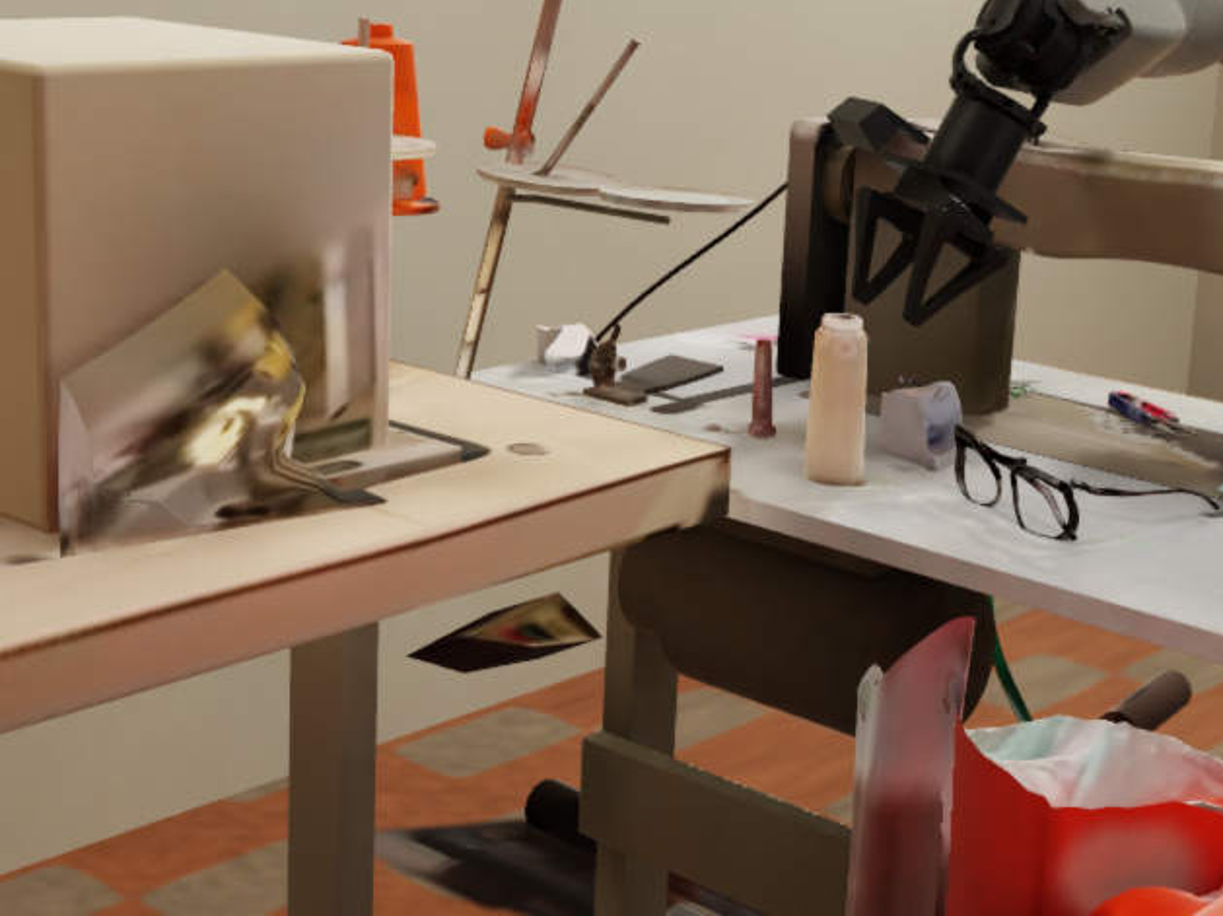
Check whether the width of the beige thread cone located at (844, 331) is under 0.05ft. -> No.
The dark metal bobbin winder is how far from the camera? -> 6ft.
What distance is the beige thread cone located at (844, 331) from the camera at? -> 5ft.
